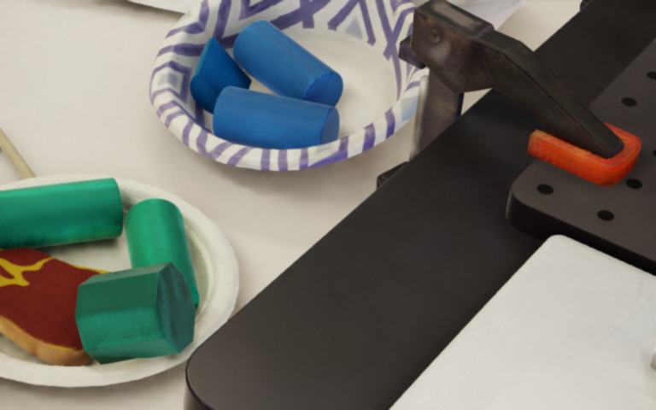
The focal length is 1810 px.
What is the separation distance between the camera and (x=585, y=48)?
79.3 cm

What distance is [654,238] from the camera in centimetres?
66.5

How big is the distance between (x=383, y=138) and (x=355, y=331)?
11.29 inches

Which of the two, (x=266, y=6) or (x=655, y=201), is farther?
(x=266, y=6)

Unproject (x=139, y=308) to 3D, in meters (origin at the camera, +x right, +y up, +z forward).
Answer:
(-0.081, -0.045, 0.780)

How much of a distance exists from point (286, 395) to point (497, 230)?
4.95 inches

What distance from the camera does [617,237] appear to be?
66.4cm

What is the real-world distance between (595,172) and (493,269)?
5.9 cm

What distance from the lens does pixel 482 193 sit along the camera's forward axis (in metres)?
0.70

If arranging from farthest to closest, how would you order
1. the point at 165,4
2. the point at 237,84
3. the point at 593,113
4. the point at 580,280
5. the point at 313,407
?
the point at 165,4
the point at 237,84
the point at 593,113
the point at 580,280
the point at 313,407

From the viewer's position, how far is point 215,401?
1.948ft

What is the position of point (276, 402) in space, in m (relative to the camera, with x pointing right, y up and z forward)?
(-0.017, -0.065, 0.596)

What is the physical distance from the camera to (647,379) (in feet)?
2.00

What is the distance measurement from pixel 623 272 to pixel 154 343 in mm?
226

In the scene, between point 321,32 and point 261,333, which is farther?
point 321,32

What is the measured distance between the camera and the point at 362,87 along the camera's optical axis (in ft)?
3.20

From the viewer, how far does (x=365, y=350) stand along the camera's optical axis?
0.62 m
